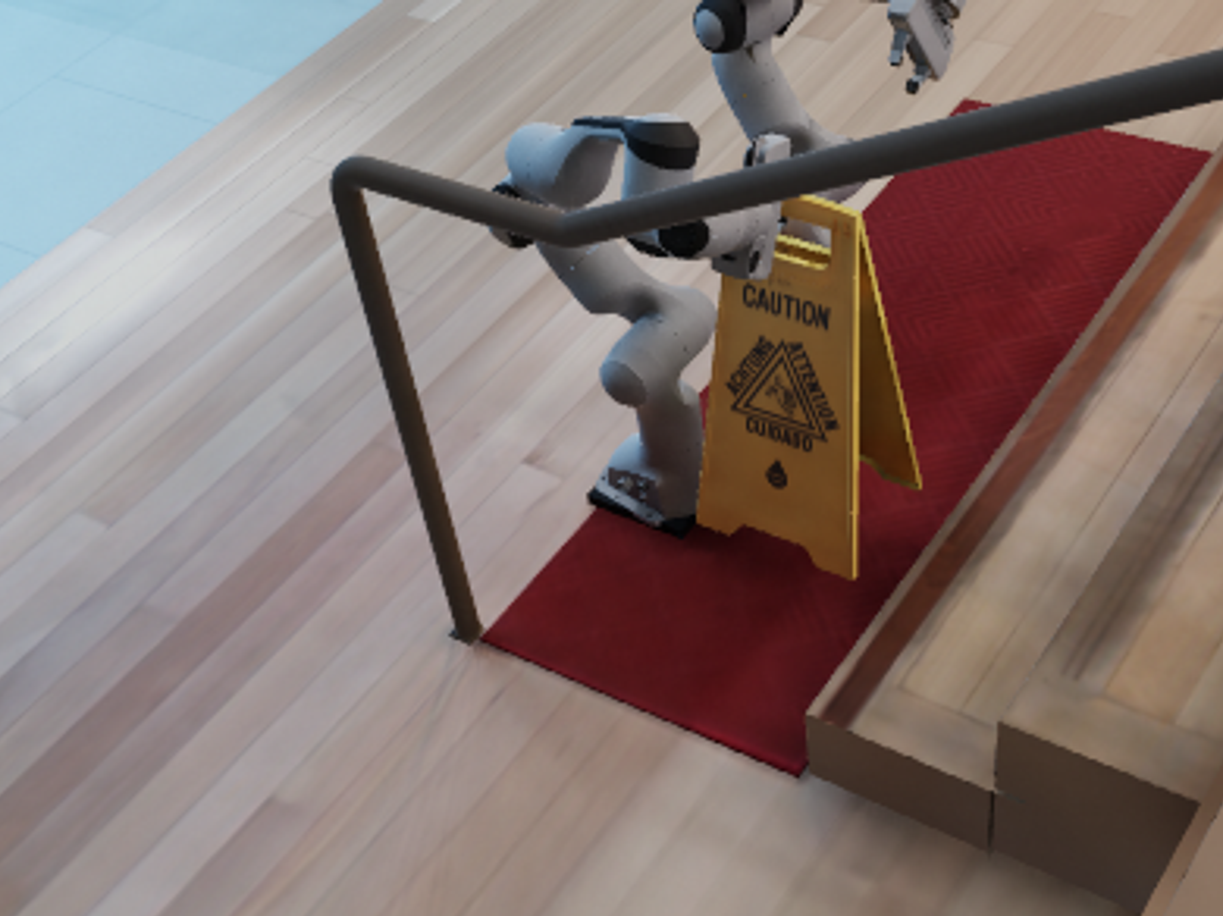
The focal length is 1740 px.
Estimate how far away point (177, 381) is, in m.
3.572
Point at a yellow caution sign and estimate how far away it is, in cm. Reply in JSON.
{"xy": [801, 334], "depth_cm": 259.2}
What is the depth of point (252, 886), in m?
2.656
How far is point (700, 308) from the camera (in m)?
2.862
